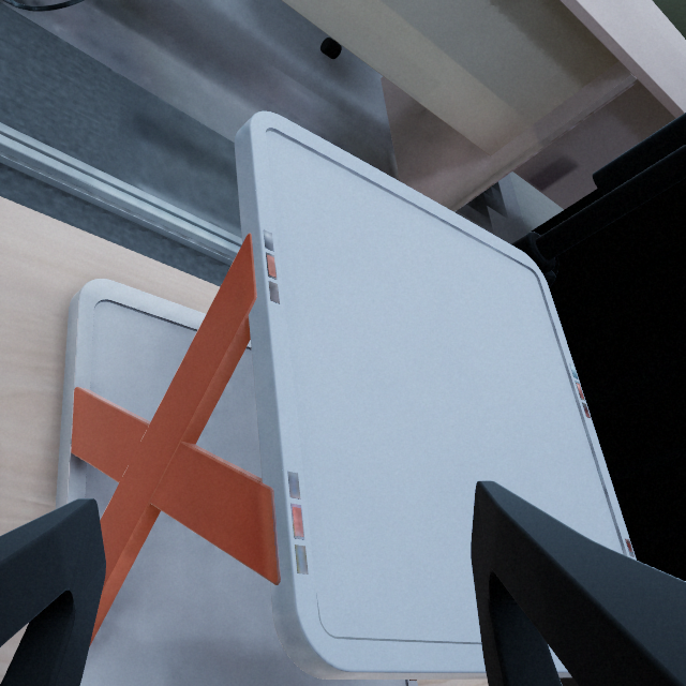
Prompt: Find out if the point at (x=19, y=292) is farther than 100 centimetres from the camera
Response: no

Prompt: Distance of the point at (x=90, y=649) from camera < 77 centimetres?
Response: yes

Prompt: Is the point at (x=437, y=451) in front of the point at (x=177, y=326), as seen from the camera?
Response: yes

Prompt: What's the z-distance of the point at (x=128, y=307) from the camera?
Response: around 48.5 centimetres

